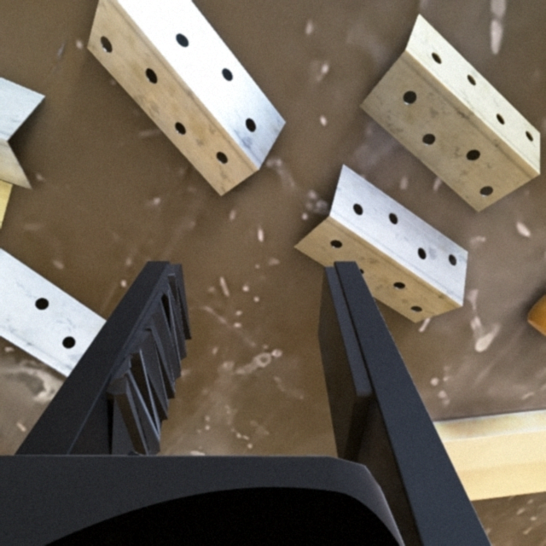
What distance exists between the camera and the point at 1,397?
18.8 cm

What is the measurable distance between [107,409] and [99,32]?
0.141 m

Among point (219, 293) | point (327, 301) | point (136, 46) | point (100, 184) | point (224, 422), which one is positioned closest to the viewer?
point (327, 301)

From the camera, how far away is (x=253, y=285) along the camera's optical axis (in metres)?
0.179

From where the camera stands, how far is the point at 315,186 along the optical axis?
0.166 m

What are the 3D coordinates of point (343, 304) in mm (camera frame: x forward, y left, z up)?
(84, -17, -8)

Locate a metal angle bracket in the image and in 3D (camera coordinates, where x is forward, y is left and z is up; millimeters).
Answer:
(433, 275), at (167, -78, -1)

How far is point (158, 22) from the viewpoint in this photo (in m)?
0.126

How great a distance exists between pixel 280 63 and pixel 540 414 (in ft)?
0.843

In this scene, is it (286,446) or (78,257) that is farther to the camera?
(286,446)

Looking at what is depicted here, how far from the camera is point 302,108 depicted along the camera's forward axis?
0.155 meters

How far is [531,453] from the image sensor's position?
213 mm

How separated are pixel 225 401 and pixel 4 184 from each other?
15.5cm

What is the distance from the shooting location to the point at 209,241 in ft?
0.558

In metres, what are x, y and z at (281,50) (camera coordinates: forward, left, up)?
(0.147, -0.003, 0.095)

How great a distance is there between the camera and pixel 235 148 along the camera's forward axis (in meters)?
0.139

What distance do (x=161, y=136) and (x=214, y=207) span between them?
39 mm

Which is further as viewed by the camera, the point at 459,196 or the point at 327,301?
the point at 459,196
